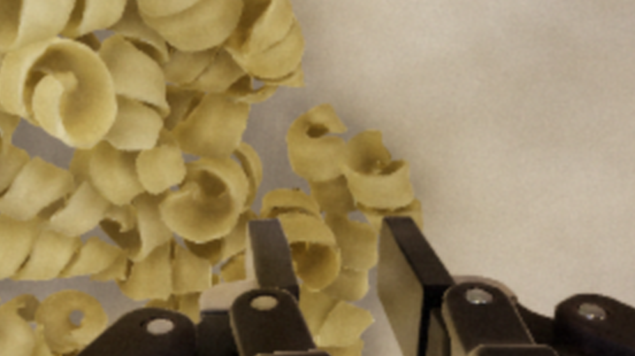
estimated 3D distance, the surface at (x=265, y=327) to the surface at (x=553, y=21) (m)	0.085
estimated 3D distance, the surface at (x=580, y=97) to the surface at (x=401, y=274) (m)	0.053
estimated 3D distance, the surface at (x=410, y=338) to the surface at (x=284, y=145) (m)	0.080
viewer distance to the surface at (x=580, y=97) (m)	0.159
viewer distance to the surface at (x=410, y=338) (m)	0.147
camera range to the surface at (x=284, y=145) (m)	0.209
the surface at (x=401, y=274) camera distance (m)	0.153
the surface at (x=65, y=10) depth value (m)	0.143
